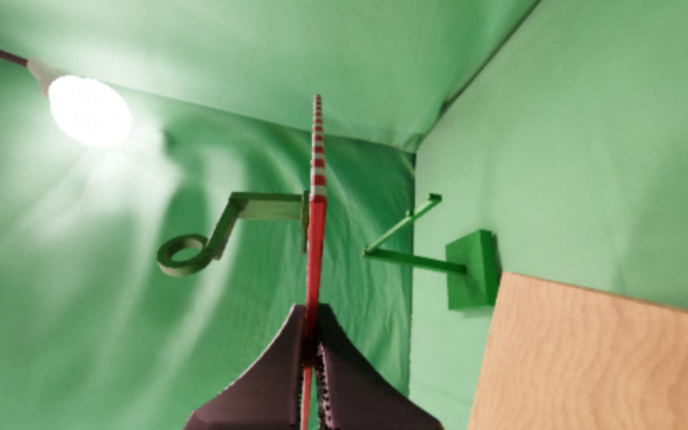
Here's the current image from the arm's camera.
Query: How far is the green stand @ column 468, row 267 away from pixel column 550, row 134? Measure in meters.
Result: My estimate is 0.196 meters.
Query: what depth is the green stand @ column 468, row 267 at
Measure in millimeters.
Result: I'd estimate 420 millimeters.
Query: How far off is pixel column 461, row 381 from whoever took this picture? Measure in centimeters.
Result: That's 40.4 centimeters.
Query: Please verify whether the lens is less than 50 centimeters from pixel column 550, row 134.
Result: yes
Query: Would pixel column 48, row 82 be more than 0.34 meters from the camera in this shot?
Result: yes
